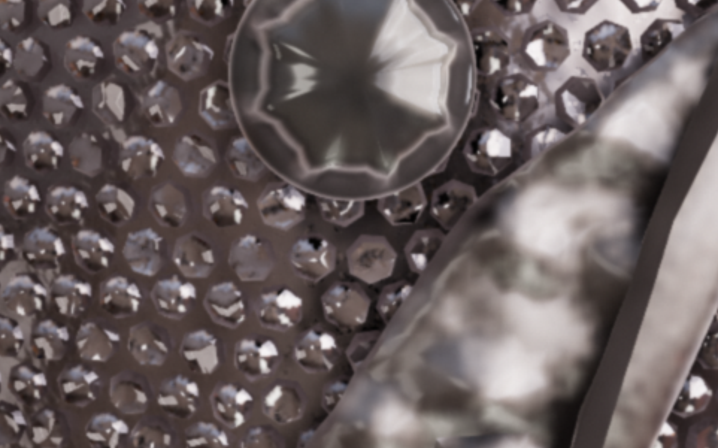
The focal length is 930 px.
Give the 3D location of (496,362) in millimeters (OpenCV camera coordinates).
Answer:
(27, 27, 184)

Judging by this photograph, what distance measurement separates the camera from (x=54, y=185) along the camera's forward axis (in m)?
0.209

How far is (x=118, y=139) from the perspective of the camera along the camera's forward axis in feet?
0.667

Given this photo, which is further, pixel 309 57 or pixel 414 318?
pixel 414 318

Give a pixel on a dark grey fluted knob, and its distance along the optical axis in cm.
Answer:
(335,70), 15.2 cm

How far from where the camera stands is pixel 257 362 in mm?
194

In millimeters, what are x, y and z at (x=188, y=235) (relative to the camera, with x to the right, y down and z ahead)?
(-37, 2, 200)

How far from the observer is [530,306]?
0.609ft

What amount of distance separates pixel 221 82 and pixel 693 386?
117 mm

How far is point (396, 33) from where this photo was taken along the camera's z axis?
15.2 centimetres

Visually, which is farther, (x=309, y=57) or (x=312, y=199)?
(x=312, y=199)

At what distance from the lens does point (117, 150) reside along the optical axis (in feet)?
0.668

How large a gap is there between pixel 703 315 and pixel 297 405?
0.084 m

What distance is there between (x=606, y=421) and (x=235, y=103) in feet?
0.311

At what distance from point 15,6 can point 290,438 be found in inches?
4.46

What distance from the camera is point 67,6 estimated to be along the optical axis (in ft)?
0.662

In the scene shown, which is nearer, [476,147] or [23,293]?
[476,147]

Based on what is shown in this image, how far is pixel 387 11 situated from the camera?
0.151 m
